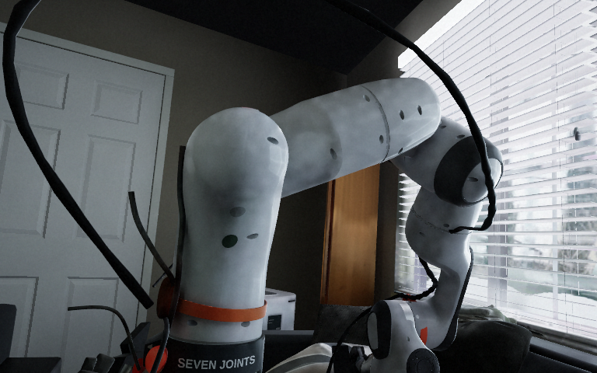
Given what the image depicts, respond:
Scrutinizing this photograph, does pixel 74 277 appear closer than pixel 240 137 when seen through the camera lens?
No

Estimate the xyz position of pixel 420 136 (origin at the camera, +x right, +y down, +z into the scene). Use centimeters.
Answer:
(16.1, -6.6, 55.0)

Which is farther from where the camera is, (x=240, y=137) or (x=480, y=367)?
(x=480, y=367)

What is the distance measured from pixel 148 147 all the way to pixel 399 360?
2180 mm

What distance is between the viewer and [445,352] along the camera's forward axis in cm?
130.5

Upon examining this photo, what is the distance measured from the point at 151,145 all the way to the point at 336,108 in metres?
2.27

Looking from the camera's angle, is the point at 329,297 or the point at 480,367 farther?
the point at 329,297

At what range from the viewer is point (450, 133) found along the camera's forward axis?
22.99 inches

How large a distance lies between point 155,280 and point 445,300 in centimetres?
208.0

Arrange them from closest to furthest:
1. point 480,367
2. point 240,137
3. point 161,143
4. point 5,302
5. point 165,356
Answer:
point 240,137, point 165,356, point 480,367, point 5,302, point 161,143

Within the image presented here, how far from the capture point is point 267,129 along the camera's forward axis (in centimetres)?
40.2

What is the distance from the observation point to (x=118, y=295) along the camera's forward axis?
2399 millimetres

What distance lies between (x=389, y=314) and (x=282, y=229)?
7.249 ft

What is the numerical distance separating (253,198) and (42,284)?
229.3 cm

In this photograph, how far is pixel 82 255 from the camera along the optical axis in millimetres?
2319

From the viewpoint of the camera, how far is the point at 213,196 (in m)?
0.40

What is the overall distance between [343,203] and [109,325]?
4.937 ft

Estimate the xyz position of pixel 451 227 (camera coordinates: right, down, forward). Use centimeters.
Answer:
(25.2, 6.7, 68.6)

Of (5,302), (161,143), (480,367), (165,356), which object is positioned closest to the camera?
(165,356)

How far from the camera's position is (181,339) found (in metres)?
0.44

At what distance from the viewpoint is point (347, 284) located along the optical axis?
226.9 centimetres

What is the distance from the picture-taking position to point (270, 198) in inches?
16.76

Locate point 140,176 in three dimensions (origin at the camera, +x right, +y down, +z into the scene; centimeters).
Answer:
(-95.8, -6.4, 251.2)
